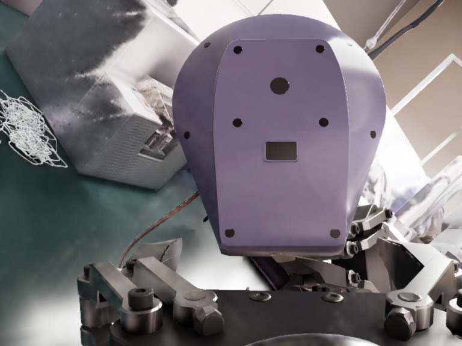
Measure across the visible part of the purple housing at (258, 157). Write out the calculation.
Physical size ≈ 9.9 cm
Endpoints: (176, 132), (362, 190)
Apparent size = √((362 − 176)² + (190 − 132)²) = 195 px
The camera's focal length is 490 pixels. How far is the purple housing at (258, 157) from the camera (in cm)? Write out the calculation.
Depth = focal length × physical size ÷ apparent size = 490 × 9.9 ÷ 195 = 24.9 cm
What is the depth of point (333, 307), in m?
0.129
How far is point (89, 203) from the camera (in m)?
0.414
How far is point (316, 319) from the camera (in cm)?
12.2
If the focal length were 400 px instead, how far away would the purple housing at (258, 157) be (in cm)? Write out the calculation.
Depth = focal length × physical size ÷ apparent size = 400 × 9.9 ÷ 195 = 20.3 cm
